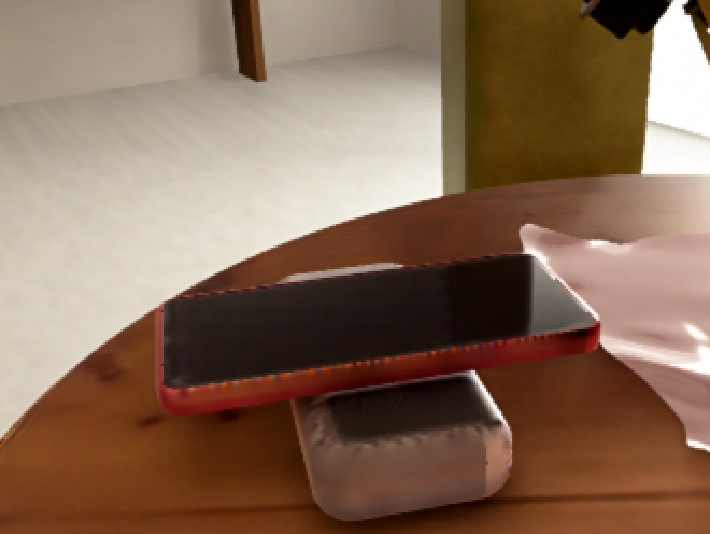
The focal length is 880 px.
- the white rounded block at (470, 451) camera range: 290 mm
- depth at the smartphone at (510, 328): 330 mm
- nearest pick (the point at (607, 57), the point at (444, 145)): The point at (607, 57)
- larger camera distance the point at (446, 414) or the point at (545, 80): The point at (545, 80)
